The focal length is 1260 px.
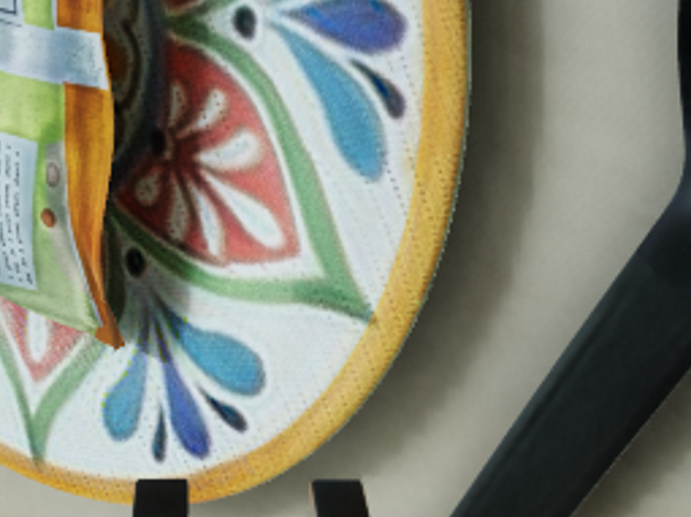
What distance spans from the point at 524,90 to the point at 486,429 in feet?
0.25

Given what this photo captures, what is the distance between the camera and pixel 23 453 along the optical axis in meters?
0.35

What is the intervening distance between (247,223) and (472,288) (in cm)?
5.3

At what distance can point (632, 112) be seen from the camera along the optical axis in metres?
0.24

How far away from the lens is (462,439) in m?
0.28

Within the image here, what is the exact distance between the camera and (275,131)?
27.2cm

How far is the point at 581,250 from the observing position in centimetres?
25.3

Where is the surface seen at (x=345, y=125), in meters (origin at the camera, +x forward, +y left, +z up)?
(0.254, 0.000, 0.026)

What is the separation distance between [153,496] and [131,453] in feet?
0.55

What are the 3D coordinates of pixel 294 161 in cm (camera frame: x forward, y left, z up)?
(26.8, 1.1, 2.0)

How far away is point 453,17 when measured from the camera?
0.23m

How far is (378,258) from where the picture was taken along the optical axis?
0.26 m

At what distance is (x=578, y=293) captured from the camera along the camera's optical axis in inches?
10.10

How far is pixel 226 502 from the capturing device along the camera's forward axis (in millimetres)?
337

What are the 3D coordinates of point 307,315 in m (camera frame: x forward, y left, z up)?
(0.276, 0.008, -0.012)
